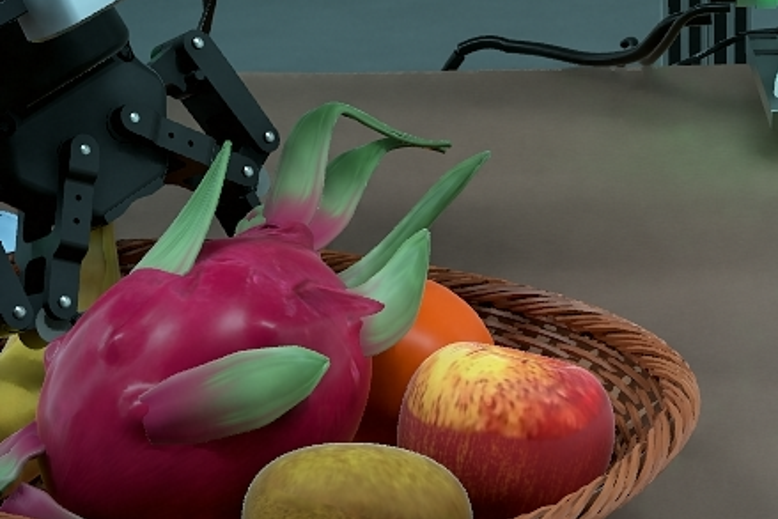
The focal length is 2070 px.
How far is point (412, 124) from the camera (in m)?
1.261
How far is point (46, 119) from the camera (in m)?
0.770
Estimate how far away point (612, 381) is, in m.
0.762
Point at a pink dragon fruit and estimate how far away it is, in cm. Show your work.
Pixel: (243, 376)
Edge pixels: (132, 271), (368, 396)
Size in pixels = √((368 - 132)² + (396 - 271)²) = 267 px
Actual size ≈ 9.0 cm
Depth = focal length · actual size / size in pixels = 2070 · 9.0 / 267 = 69.8 cm
